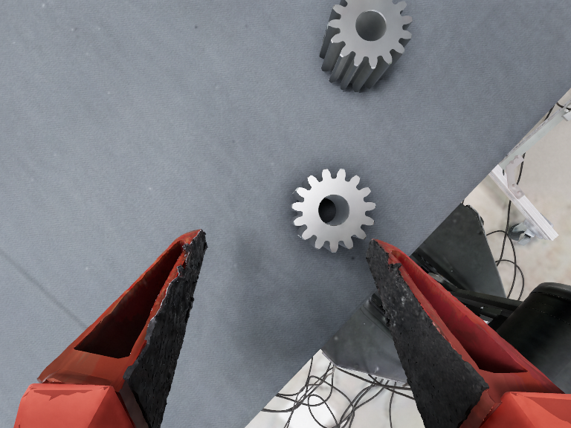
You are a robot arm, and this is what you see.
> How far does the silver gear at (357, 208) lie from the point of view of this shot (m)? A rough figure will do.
0.13 metres
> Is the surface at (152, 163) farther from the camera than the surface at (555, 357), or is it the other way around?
the surface at (555, 357)
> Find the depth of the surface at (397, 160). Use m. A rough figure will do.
0.15 metres
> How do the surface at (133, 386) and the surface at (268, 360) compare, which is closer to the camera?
the surface at (133, 386)
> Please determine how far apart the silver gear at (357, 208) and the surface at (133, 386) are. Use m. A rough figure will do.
0.11 metres
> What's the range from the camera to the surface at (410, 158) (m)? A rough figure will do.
0.15 metres
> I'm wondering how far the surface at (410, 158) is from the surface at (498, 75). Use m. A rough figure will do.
0.07 metres
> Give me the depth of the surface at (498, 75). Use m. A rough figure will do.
0.16 metres
